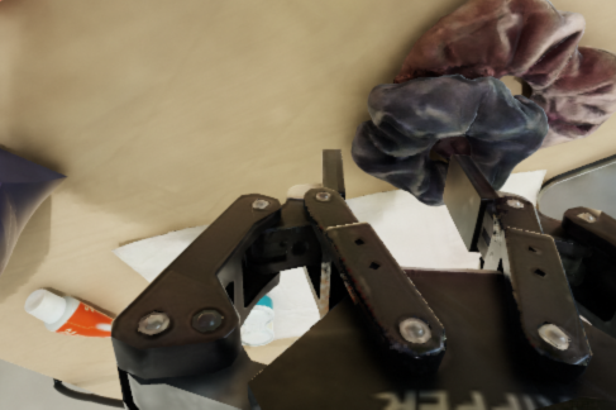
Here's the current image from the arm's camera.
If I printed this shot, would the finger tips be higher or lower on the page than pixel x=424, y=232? higher
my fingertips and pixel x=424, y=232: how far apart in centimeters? 14.0cm
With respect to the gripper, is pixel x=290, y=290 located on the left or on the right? left
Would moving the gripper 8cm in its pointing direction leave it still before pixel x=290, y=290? yes
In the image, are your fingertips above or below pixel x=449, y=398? above
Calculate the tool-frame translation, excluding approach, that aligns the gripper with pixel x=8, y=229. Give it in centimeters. left by 17.5cm; down by 3.4cm
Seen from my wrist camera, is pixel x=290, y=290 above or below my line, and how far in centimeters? down by 15.6cm
